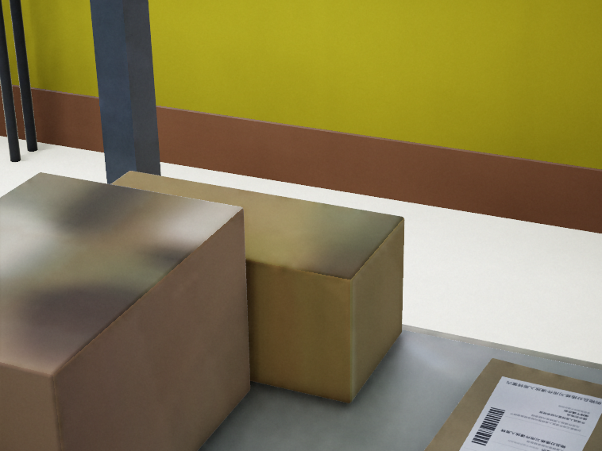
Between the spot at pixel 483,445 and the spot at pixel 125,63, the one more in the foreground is the spot at pixel 483,445.
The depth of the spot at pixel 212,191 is 107.9 cm.
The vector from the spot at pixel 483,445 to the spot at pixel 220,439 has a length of 19.8 cm.
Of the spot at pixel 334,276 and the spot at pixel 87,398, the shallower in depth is the spot at pixel 87,398.
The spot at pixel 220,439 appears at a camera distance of 94.1 cm.
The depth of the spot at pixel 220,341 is 93.0 cm.
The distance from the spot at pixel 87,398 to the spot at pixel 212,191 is 34.5 cm.
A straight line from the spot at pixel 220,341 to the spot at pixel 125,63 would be 45.7 cm long.
